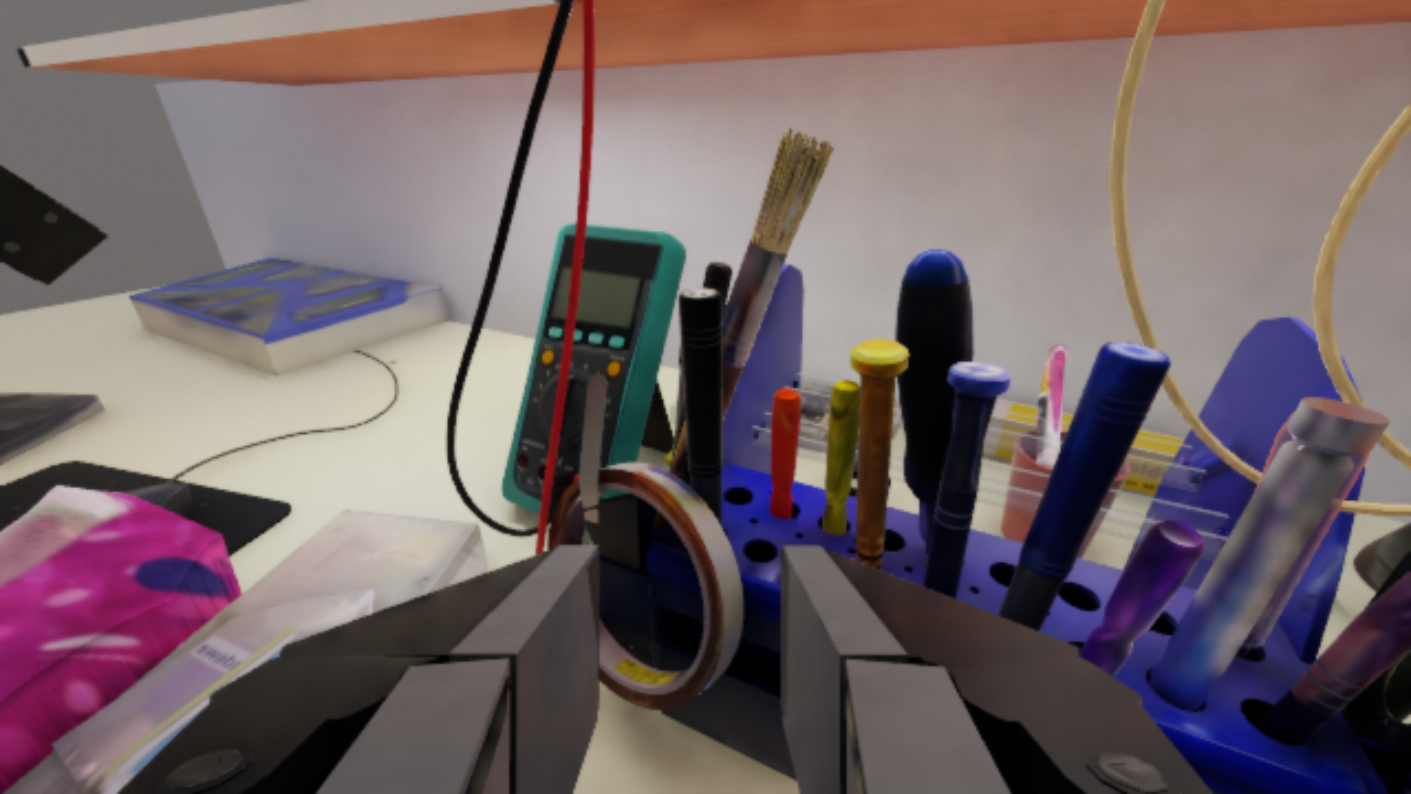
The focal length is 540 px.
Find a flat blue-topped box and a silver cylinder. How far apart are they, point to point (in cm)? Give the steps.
Flat blue-topped box: at (232, 303), depth ≈ 63.1 cm
Silver cylinder: at (1257, 552), depth ≈ 12.6 cm
Offset in the image plane ≈ 69.6 cm
Depth offset = 63.1 − 12.6 = 50.5 cm
Distance = √(offset in the image plane² + depth offset²) = √(69.6² + 50.5²) = 86.0 cm
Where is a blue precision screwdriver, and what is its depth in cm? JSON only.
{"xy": [1121, 409], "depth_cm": 12.1}
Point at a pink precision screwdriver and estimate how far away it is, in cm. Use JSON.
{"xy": [1334, 678], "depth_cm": 12.7}
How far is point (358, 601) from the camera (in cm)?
23.8
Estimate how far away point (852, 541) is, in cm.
20.2
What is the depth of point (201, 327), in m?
0.593
